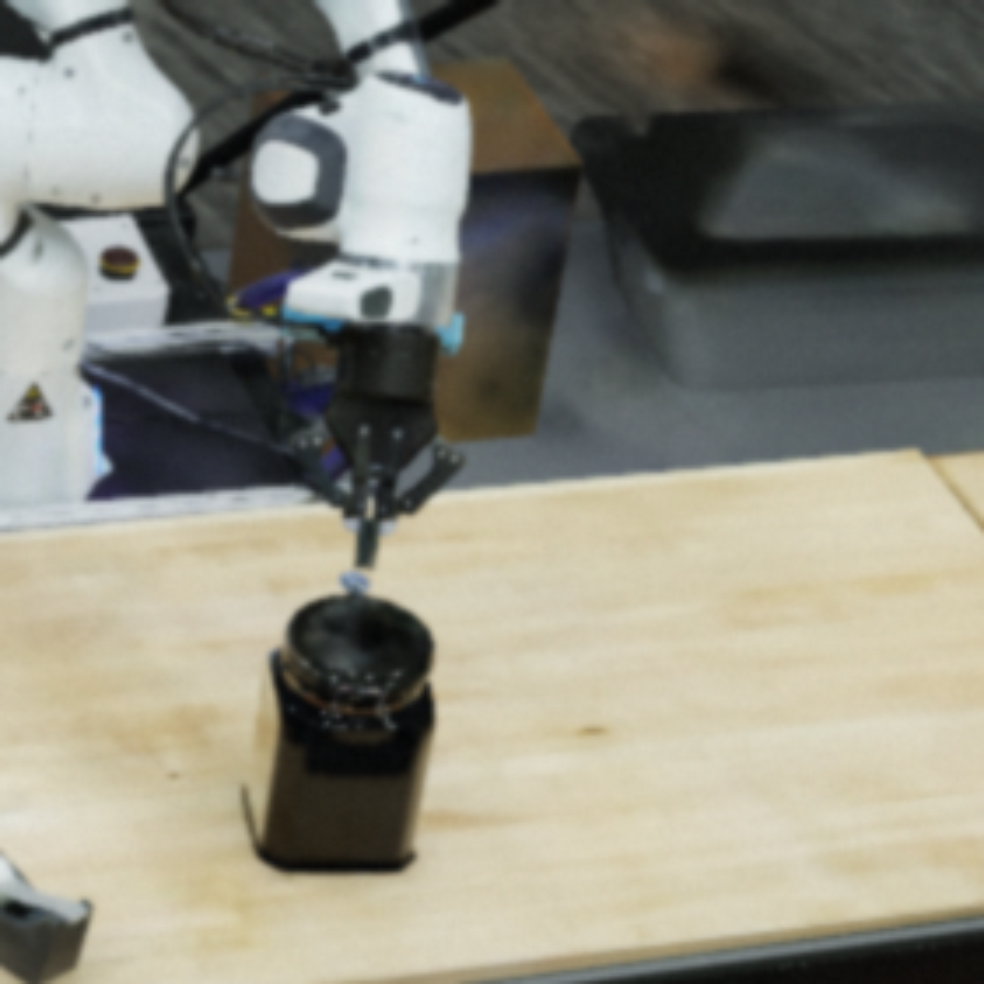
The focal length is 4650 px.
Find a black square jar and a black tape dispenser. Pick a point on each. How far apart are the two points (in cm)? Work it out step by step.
Black square jar: at (358, 677), depth ~ 329.8 cm
Black tape dispenser: at (43, 929), depth ~ 322.8 cm
Difference across the image ~ 28.5 cm
Depth difference = 329.8 - 322.8 = 7.0 cm
Straight-line distance = sqrt(difference across the image**2 + depth difference**2) = sqrt(28.5**2 + 7.0**2) = 29.3 cm
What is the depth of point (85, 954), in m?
3.297
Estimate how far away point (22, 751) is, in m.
3.489
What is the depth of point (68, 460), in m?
3.797
